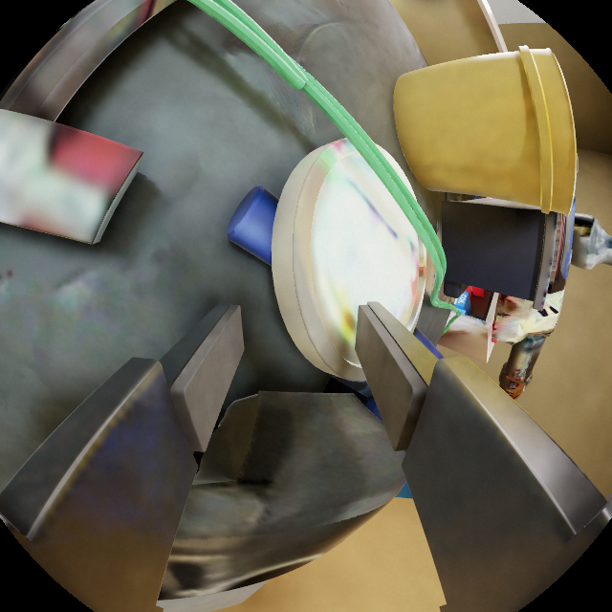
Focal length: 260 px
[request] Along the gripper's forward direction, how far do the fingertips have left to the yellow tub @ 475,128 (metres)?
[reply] About 0.027 m
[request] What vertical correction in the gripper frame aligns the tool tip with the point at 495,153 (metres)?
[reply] Up: 0.080 m
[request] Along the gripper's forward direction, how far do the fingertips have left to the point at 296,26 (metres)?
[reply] About 0.023 m
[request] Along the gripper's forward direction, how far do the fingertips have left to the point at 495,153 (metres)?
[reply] About 0.024 m
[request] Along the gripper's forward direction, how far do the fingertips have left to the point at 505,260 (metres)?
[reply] About 0.074 m
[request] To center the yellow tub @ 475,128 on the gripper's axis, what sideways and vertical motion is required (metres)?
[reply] Right: 0.088 m, up: 0.092 m
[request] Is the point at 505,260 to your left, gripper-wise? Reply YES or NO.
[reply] NO
